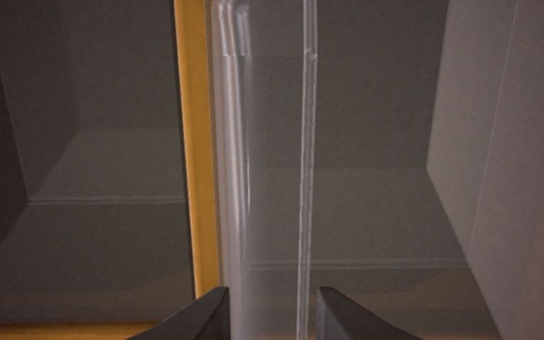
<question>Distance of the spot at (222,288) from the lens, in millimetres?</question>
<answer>Roughly 112 mm.</answer>
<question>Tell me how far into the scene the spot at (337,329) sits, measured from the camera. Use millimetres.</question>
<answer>Estimated at 86 mm.</answer>
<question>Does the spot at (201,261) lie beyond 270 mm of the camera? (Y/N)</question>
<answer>N</answer>
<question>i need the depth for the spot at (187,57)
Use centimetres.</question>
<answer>Roughly 14.3 cm.</answer>
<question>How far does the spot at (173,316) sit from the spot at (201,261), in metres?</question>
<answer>Roughly 0.083 m in a straight line.</answer>
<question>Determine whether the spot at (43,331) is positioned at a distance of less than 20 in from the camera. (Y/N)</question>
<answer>Y</answer>
